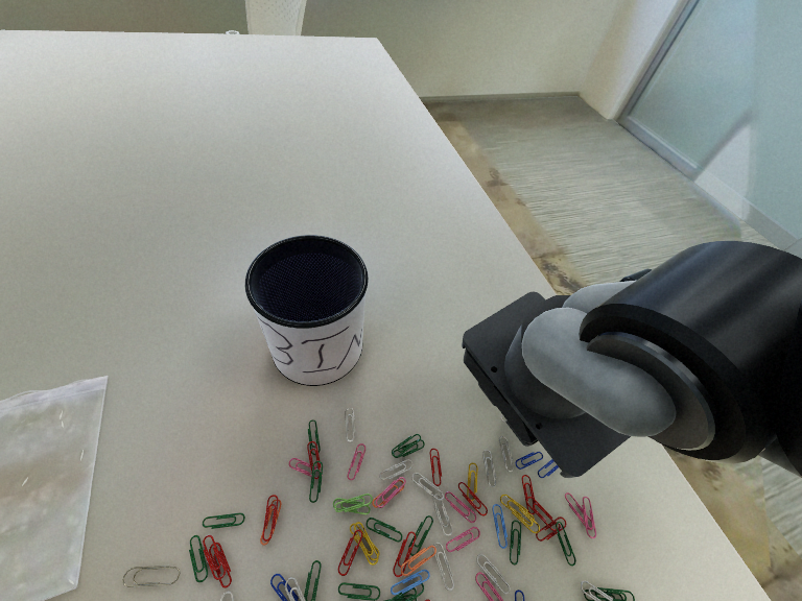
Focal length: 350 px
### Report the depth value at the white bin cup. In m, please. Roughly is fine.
The white bin cup sits about 0.32 m away.

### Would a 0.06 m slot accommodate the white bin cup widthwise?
no

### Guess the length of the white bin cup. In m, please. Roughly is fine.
I'd say 0.12 m.

